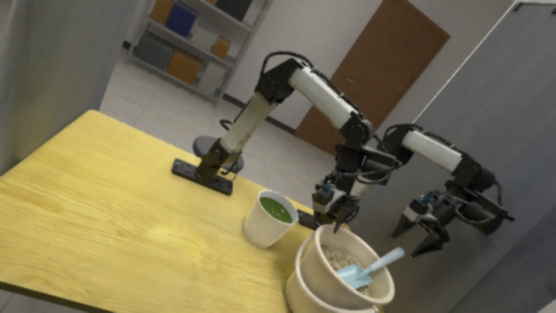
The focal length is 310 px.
(1) Next, the distance between the light blue utensil at (358,280) and the point at (299,83).
Solution: 510 mm
(2) How far away from the viewer does the point at (359,286) sit?
Solution: 730 mm
(3) Say whether the white container at (259,228) is located less than 500 mm from the camera that shot this. Answer yes or no.
Solution: No
(4) Identify the one closer to the camera: the point at (299,83) or the point at (443,96).
Solution: The point at (299,83)
(5) How far away from the viewer does the light blue utensil at (358,280) sit?
Solution: 767 mm
